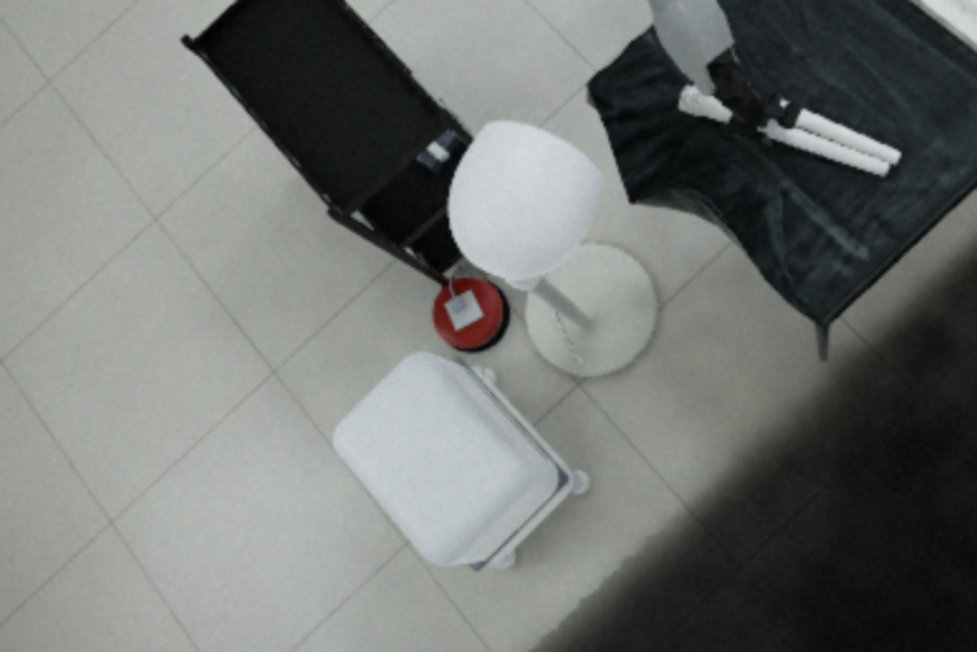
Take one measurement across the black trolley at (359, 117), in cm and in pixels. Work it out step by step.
Physical size ≈ 32.5 cm
Edge pixels: (299, 173), (410, 71)
Size in the image = √((410 − 299)² + (173 − 71)²) = 151 px
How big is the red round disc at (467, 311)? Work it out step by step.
Physical size ≈ 20.4 cm
Edge pixels: (440, 288), (499, 338)
Size in the image = √((499 − 440)² + (338 − 288)²) = 77 px
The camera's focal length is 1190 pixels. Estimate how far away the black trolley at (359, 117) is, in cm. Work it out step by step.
Distance = focal length × physical size ÷ size in the image = 1190 × 32.5 ÷ 151 = 256.1 cm
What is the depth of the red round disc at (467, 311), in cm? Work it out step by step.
Distance = focal length × physical size ÷ size in the image = 1190 × 20.4 ÷ 77 = 315.3 cm
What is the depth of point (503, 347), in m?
3.117
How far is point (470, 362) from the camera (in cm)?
312.5
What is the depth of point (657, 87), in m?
2.399
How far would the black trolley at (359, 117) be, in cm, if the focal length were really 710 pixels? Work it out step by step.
Distance = focal length × physical size ÷ size in the image = 710 × 32.5 ÷ 151 = 152.8 cm
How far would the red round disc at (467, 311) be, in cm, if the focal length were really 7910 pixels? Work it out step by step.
Distance = focal length × physical size ÷ size in the image = 7910 × 20.4 ÷ 77 = 2095.6 cm
